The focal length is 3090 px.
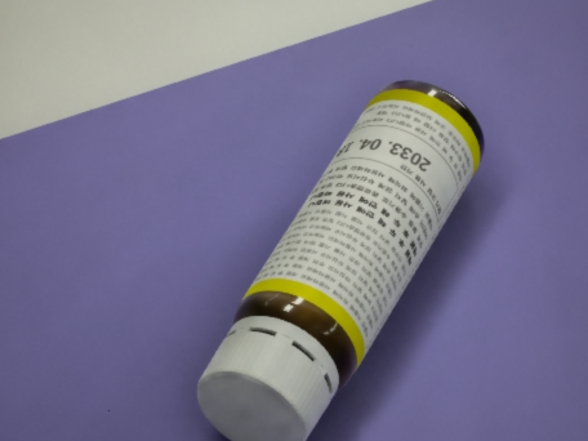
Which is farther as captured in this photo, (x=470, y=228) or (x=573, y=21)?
(x=573, y=21)

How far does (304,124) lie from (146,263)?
47 millimetres

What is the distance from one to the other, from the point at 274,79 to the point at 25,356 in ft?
0.276

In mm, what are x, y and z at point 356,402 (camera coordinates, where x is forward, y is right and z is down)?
(554, 11, 33)

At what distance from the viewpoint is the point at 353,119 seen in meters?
0.602

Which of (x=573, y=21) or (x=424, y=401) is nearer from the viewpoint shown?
(x=424, y=401)

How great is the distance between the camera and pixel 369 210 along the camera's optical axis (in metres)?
0.554

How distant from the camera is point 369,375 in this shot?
1.833ft

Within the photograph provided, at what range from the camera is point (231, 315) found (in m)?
0.568

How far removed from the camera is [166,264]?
57.6 centimetres

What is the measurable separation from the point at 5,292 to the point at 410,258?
76 mm

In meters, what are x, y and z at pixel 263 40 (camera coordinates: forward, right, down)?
(0.619, -0.006, -0.036)

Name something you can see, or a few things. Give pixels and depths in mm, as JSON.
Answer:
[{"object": "white bottle", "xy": [414, 192], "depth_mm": 561}]

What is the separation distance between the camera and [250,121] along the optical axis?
0.601 m

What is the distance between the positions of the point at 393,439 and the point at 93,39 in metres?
0.117

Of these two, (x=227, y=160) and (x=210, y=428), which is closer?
(x=210, y=428)

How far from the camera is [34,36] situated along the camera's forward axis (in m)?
0.619

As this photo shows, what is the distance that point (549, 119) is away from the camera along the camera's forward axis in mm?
603
